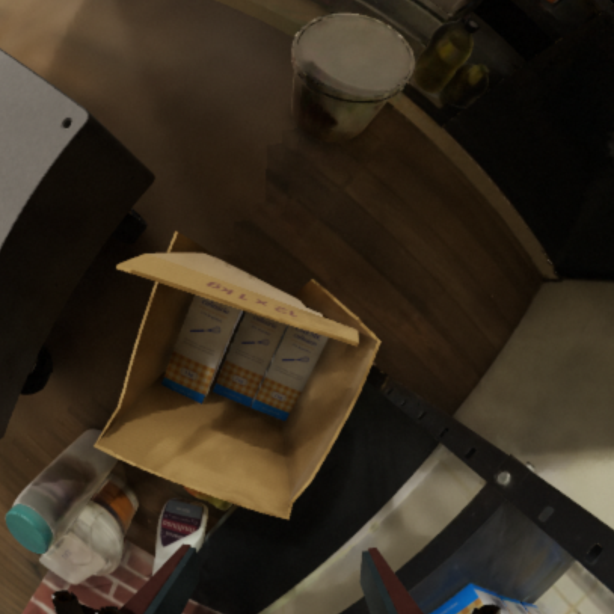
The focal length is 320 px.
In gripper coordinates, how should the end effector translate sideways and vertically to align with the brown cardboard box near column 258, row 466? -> Aligning the claw with the brown cardboard box near column 258, row 466 in the gripper's own frame takes 3.8 cm to the left and 1.3 cm down.
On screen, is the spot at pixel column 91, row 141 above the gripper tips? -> Yes.
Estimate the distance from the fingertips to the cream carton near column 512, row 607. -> Around 29.6 cm, I'd say.
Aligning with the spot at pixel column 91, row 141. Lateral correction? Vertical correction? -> Shift it 17.8 cm to the left and 30.1 cm up.
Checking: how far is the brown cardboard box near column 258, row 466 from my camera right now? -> Roughly 38.2 cm.
